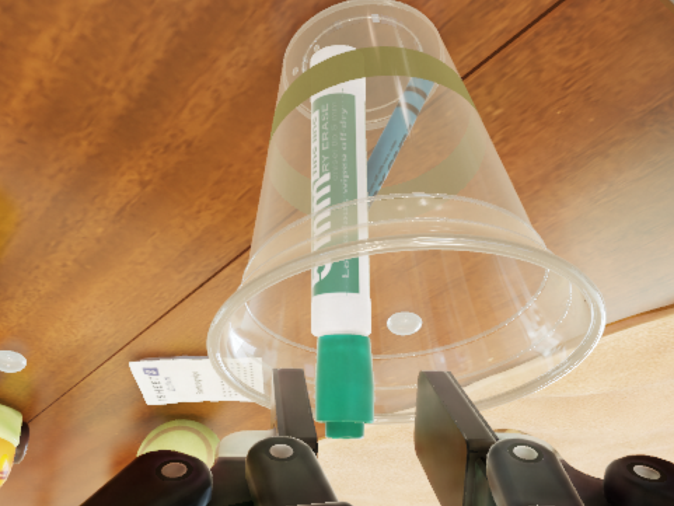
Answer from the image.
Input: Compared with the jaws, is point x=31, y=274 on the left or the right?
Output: left
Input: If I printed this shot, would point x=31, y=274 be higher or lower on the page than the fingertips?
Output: higher
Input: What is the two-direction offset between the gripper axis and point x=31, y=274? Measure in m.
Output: left by 0.133, down by 0.015
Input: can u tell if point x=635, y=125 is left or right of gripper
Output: right
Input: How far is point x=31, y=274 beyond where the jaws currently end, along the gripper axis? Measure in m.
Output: 0.179
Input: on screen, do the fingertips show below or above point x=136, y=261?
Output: below
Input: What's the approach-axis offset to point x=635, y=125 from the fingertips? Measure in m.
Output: 0.106
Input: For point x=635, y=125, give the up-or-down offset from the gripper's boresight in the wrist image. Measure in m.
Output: up by 0.061
